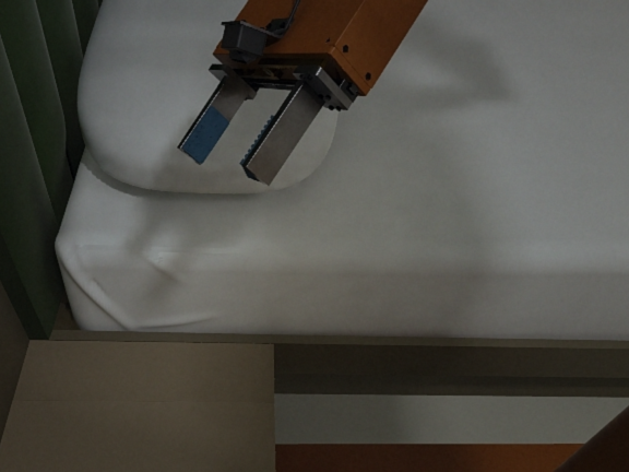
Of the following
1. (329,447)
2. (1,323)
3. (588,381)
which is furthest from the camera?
(588,381)

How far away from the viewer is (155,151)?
819mm

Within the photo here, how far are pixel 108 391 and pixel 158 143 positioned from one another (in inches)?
14.63

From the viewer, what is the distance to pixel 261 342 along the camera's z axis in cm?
96.2

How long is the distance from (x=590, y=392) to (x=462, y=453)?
0.516 m

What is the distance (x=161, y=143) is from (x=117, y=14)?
12.59 inches

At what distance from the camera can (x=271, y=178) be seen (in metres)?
0.410

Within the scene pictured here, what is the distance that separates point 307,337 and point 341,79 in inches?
24.94

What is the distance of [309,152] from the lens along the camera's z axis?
2.850ft

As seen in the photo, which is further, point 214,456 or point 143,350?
point 143,350

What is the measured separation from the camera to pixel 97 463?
812 mm

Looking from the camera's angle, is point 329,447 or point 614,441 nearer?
point 614,441

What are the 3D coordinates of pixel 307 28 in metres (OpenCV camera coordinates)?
(-0.005, -0.143, 0.419)

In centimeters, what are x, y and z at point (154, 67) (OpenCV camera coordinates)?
(-24.0, -25.3, 89.9)

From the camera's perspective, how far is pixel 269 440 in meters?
0.861

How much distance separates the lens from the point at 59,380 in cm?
88.3

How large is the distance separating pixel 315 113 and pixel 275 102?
1.579 feet

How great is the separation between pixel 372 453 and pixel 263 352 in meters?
0.237

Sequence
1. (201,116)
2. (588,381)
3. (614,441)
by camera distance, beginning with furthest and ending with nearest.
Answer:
(588,381), (201,116), (614,441)

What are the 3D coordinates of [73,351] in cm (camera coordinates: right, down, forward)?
(-37.0, 17.7, 91.6)

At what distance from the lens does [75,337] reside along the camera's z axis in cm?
93.1

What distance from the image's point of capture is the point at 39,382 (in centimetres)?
87.7

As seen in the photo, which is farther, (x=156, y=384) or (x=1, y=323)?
(x=156, y=384)
